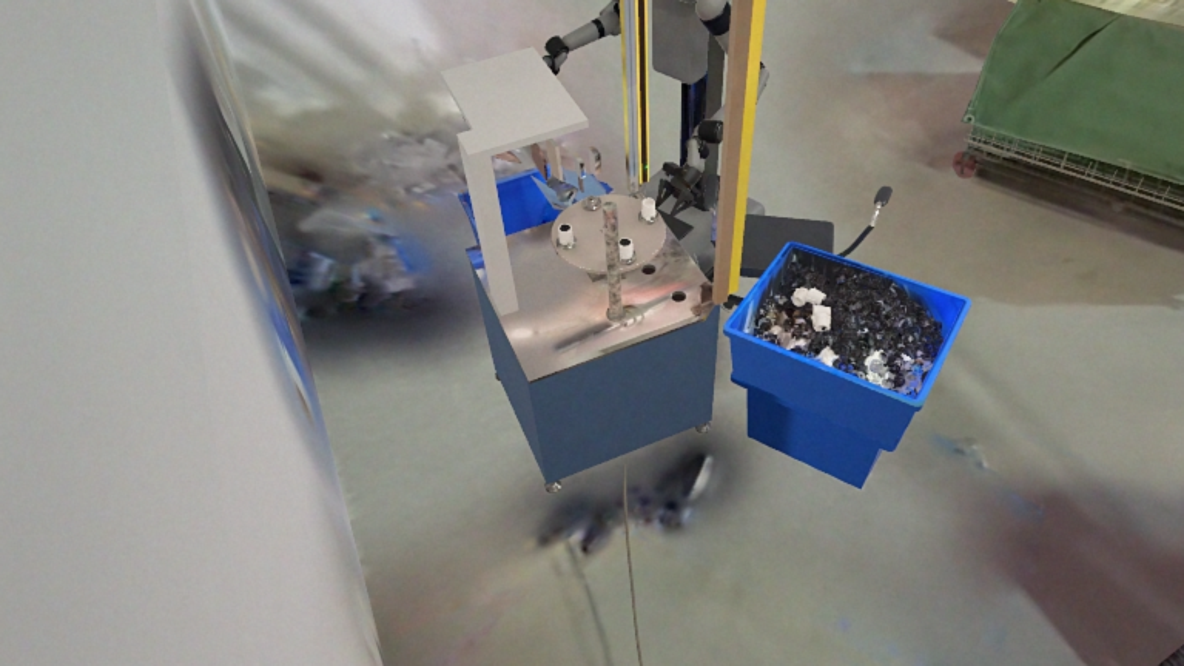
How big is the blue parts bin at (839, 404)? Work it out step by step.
Actual size ≈ 53.6 cm
Edge pixels: (749, 292), (936, 375)
Apparent size = √((936 − 749)² + (375 − 292)²) = 205 px
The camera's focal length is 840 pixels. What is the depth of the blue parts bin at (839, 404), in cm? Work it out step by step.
Distance from the camera = focal length × actual size ÷ apparent size = 840 × 53.6 ÷ 205 = 219.6 cm
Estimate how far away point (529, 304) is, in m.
2.281
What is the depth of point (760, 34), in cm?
168.1
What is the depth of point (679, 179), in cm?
231.3
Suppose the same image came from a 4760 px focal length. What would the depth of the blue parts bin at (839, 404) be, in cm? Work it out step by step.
Distance from the camera = focal length × actual size ÷ apparent size = 4760 × 53.6 ÷ 205 = 1244.6 cm
